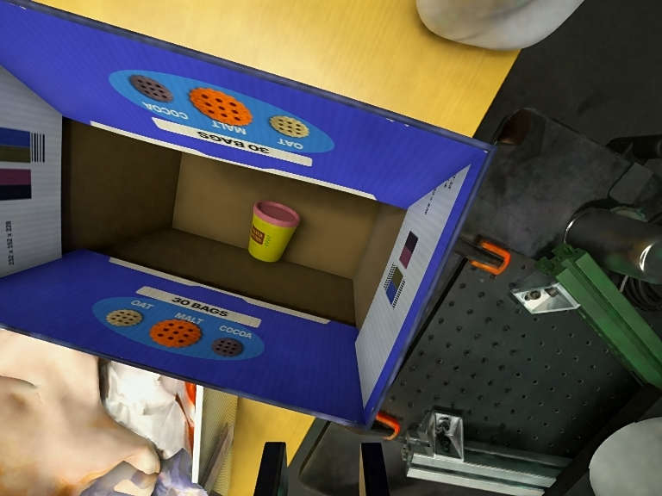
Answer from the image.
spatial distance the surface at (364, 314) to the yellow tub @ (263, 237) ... 13.9cm
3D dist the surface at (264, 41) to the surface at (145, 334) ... 30.3cm
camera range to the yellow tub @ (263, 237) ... 33.6cm
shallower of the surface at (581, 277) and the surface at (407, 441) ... The surface at (581, 277)
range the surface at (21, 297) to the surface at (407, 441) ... 44.4cm
